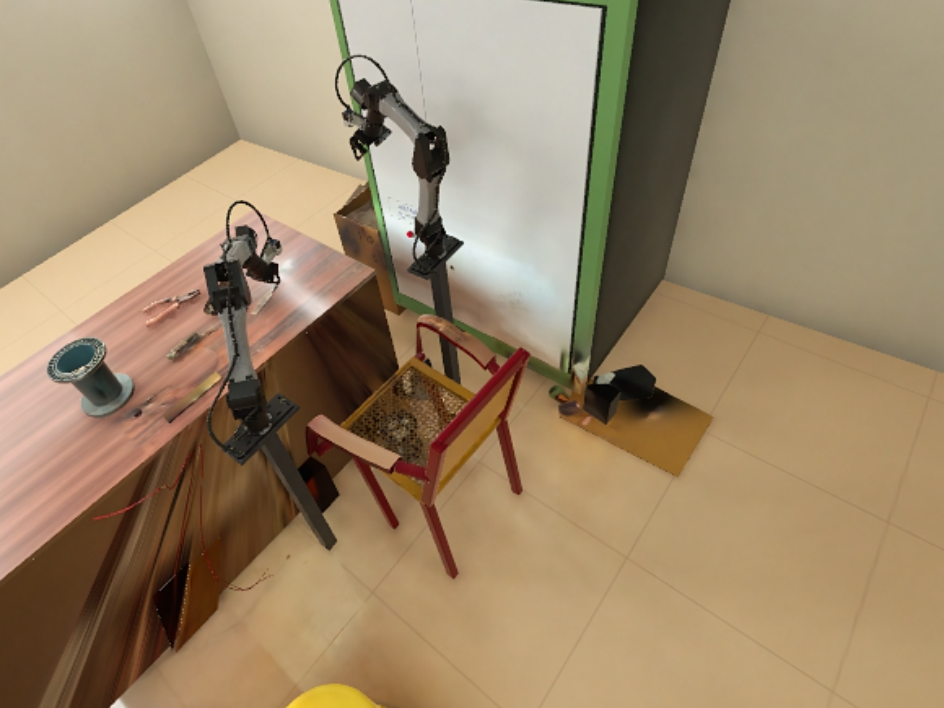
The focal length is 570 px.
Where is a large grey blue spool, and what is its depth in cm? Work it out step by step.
Position in the image: (98, 380)
Opposite edges: (63, 346), (123, 406)
Span in pixels = √((123 − 63)² + (406 − 346)²) = 85 px
Actual span ≈ 23.0 cm
Depth = focal length × actual span / span in pixels = 570 × 23.0 / 85 = 154.2 cm
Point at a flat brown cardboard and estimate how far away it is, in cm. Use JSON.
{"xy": [668, 430], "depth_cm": 220.8}
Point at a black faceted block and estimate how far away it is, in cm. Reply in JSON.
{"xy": [629, 384], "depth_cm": 224.5}
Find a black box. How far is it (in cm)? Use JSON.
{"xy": [601, 402], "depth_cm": 218.9}
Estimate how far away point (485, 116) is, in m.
1.696
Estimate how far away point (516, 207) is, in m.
1.848
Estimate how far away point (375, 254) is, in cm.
260.5
